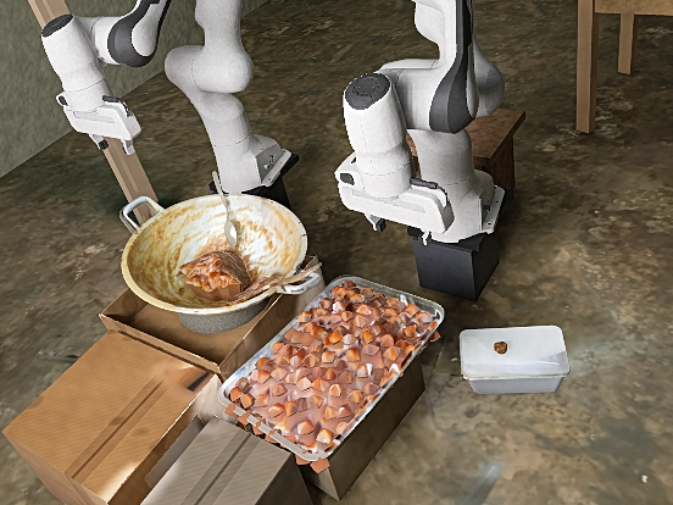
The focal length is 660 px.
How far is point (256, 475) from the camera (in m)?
1.037
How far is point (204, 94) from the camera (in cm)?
164.8
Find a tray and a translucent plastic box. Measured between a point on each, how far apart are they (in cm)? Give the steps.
Tray: pixel (418, 300), depth ~ 118.1 cm
Translucent plastic box: pixel (483, 388), depth ~ 127.1 cm
Gap in the image plane ~ 22.9 cm
Depth gap = 127.1 - 118.1 = 9.0 cm
Straight-line distance = sqrt(gap in the image plane**2 + depth gap**2) = sqrt(22.9**2 + 9.0**2) = 24.6 cm
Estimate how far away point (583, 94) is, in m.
1.859
